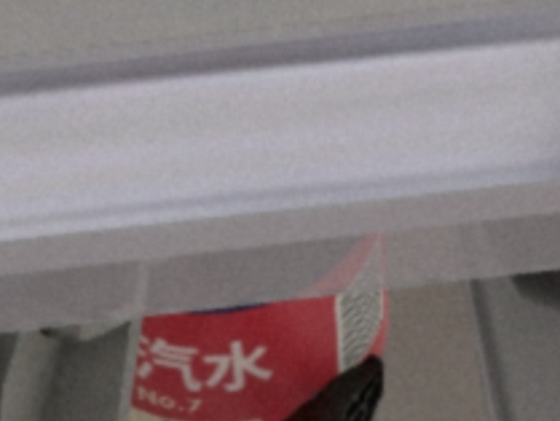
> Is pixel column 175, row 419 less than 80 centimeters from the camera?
Nope
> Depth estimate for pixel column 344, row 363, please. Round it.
Approximately 108 centimeters
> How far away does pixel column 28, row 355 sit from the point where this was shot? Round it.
Approximately 99 centimeters
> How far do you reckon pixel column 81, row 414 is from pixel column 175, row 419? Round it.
Approximately 7 centimeters
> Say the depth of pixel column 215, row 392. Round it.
Approximately 106 centimeters
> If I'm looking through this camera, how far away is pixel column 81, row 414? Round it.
Approximately 101 centimeters
